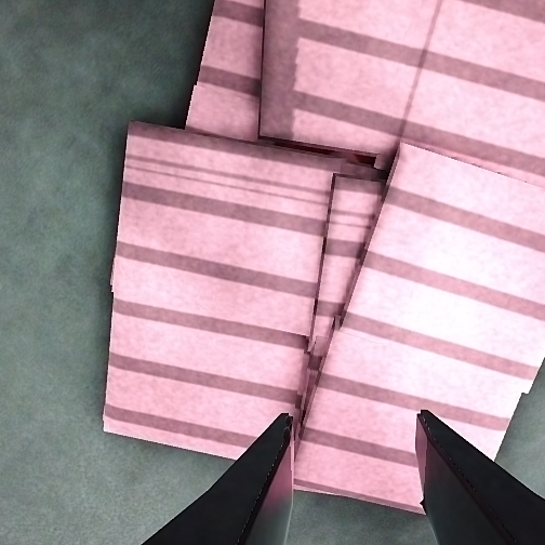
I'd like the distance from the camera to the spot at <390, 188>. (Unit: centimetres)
19.2 cm
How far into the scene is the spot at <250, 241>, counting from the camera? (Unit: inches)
8.4 in
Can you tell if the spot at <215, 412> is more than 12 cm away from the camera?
Yes
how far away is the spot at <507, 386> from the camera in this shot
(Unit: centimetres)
20.8 cm
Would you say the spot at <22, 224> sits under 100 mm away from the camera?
No
